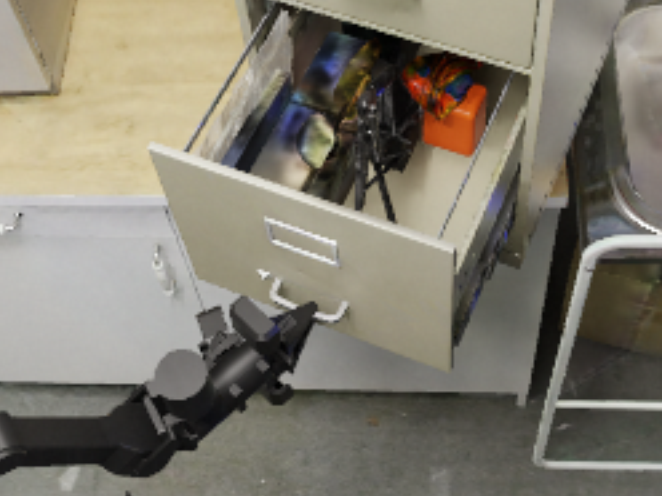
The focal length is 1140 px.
Prompt: Which of the counter cupboard door at pixel (1,284) and the point at (166,457) is at the greater distance from the camera?
Response: The counter cupboard door at pixel (1,284)

Prompt: Range to the point at (660,321)?
Response: 2.36 m

Prompt: Depth reading at the point at (326,116)?
Response: 1.43 m

Prompt: What's the z-distance of the point at (124,137) from the camera?
Response: 1.77 m

